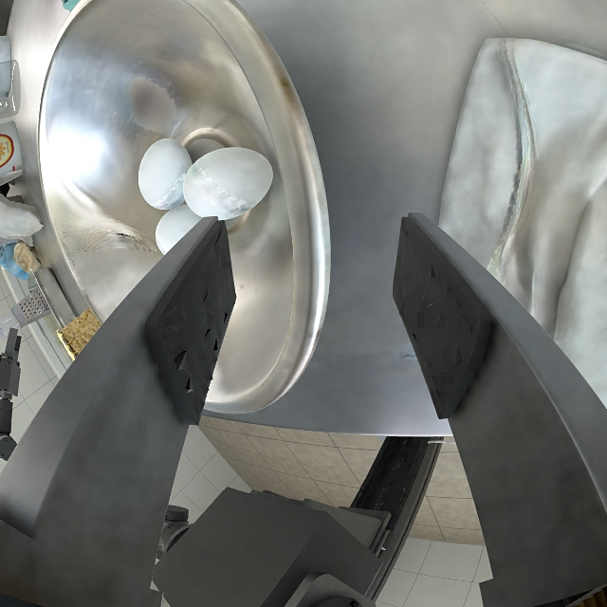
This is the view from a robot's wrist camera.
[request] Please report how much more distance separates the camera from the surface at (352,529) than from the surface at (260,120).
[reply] The depth offset of the surface at (352,529) relative to the surface at (260,120) is 28.2 centimetres.
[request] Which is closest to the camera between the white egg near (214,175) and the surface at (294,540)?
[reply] Between the white egg near (214,175) and the surface at (294,540), the one that comes first in depth is the white egg near (214,175).
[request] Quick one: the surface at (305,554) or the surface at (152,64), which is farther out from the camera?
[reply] Comparing the surface at (152,64) with the surface at (305,554), the object at greater depth is the surface at (305,554).
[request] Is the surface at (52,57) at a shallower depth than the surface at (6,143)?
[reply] yes
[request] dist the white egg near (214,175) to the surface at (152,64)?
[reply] The white egg near (214,175) and the surface at (152,64) sit about 11.6 centimetres from each other.
